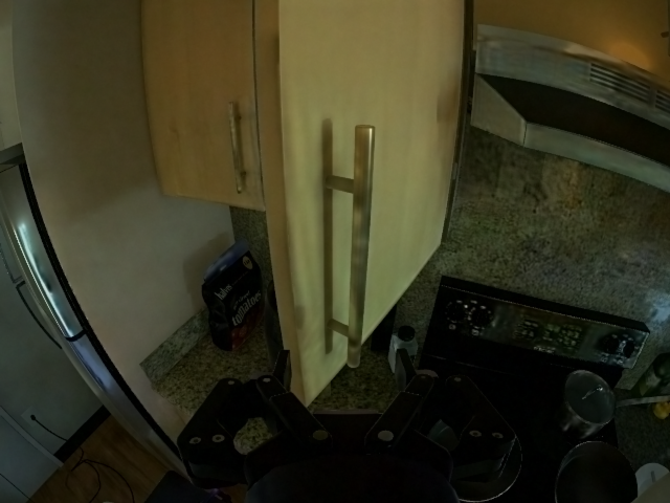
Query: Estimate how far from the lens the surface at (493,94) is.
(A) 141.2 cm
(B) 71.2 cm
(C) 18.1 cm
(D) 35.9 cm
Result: D
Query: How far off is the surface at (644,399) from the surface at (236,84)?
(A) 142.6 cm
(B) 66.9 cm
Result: A
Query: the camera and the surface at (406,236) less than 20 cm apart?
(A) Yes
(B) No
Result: B
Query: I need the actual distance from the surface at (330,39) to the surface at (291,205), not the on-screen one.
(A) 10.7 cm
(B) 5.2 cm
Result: A
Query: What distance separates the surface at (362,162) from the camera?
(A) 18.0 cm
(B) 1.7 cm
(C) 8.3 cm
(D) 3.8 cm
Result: A
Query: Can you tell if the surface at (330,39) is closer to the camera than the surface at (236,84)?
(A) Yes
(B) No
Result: A
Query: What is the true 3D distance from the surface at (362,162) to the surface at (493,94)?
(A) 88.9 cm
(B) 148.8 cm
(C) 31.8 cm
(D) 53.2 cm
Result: C
